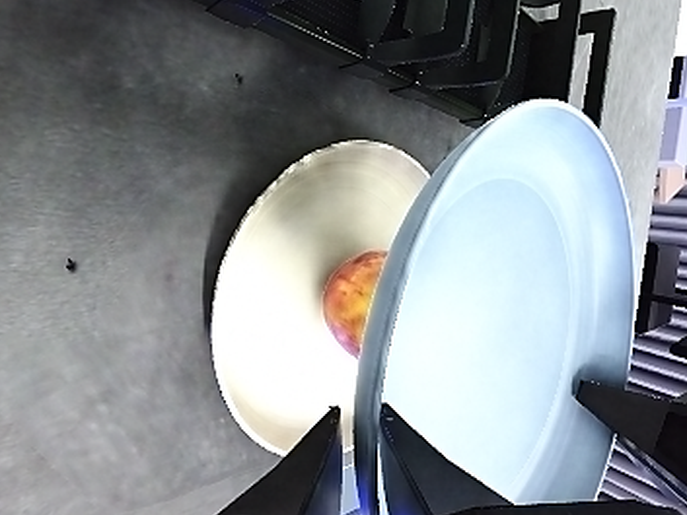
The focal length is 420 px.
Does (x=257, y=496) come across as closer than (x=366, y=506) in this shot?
Yes

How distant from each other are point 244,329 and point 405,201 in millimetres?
145

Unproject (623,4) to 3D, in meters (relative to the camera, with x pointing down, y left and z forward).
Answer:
(-0.353, -0.390, 0.537)

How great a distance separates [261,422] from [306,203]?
0.423 ft

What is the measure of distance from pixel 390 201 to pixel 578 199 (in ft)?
0.42

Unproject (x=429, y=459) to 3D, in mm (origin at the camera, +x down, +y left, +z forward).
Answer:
(42, -18, 93)

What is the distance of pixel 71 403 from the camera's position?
0.662ft

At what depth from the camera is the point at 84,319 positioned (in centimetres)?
19.8

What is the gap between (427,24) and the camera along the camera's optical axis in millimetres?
268

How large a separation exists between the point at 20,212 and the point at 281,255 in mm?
123

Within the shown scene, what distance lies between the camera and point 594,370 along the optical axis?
23.2 centimetres

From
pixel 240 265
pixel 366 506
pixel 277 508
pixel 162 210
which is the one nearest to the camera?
pixel 277 508

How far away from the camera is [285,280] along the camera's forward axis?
25.7 centimetres

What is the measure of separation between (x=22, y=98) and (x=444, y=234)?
0.569ft

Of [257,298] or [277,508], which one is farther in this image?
[257,298]

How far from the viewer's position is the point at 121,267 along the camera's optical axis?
20.3 cm

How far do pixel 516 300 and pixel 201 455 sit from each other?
190 mm

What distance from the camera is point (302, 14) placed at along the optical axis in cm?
22.4

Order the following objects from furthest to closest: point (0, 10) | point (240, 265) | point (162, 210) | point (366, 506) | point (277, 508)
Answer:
point (240, 265)
point (162, 210)
point (0, 10)
point (366, 506)
point (277, 508)

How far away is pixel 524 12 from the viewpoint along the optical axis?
1.127 ft

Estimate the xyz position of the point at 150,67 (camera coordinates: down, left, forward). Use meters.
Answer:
(-0.091, 0.089, 0.192)

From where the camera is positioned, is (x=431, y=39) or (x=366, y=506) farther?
(x=431, y=39)

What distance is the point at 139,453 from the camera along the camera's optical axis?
0.23 metres
